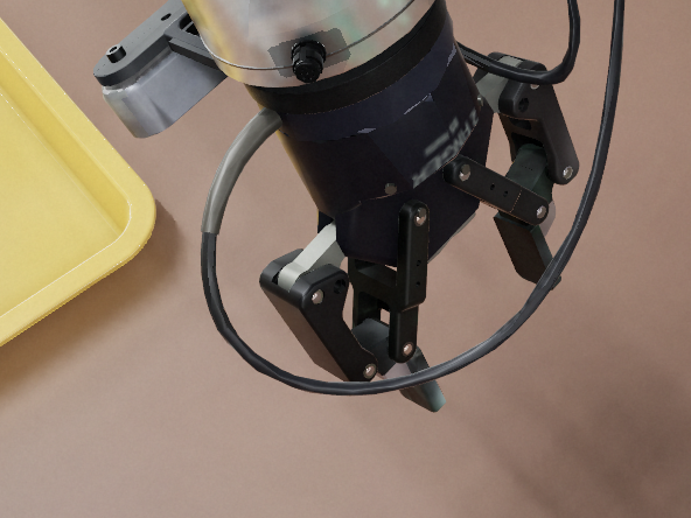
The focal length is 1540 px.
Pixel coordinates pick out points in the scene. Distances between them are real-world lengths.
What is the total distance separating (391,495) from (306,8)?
350 mm

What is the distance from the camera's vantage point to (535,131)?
617 mm

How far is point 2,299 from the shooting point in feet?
2.858

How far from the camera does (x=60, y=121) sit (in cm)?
90.2

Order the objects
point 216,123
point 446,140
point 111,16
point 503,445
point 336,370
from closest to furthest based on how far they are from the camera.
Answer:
point 446,140
point 336,370
point 503,445
point 216,123
point 111,16

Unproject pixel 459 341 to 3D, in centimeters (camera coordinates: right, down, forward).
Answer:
(6.0, 4.4, 81.4)

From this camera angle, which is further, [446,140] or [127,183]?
[127,183]

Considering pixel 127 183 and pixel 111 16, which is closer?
pixel 127 183

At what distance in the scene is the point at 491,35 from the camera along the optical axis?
93.2cm

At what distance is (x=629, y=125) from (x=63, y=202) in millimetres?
332

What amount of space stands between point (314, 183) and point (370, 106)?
0.157 feet

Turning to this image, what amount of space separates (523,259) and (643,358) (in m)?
0.165

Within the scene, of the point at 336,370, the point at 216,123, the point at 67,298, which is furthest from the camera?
the point at 216,123

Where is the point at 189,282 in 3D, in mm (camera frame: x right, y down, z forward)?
(-88, 13, 862)

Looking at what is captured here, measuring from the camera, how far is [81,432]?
2.681ft

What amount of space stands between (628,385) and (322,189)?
0.290 meters

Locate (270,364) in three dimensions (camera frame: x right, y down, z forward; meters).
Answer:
(-0.027, 0.037, 0.541)

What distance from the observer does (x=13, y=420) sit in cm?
82.8

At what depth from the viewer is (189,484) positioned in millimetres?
790

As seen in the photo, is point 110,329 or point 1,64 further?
point 1,64

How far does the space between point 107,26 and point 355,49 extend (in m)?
0.523

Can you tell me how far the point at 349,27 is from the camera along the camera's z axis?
490 mm

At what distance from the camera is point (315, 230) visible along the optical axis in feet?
2.853
